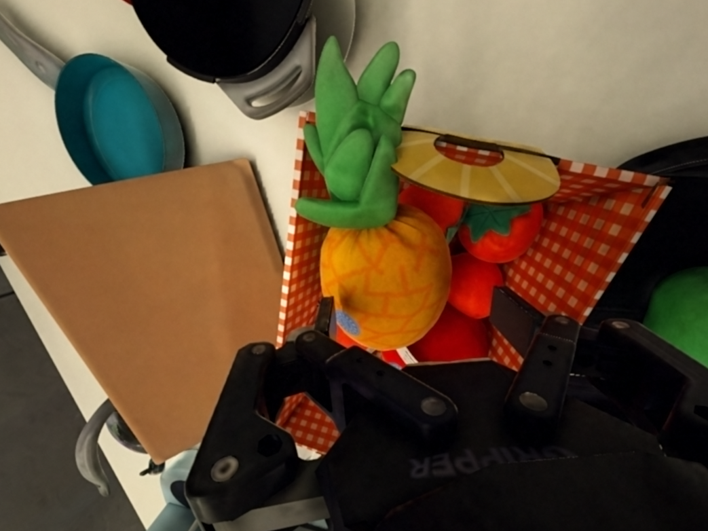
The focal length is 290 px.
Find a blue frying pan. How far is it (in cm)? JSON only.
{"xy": [98, 107], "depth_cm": 27.6}
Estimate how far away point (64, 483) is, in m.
0.81
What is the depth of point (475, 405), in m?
0.08
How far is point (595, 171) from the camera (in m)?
0.14
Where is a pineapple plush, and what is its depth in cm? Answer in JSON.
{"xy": [397, 302], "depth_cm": 15.3}
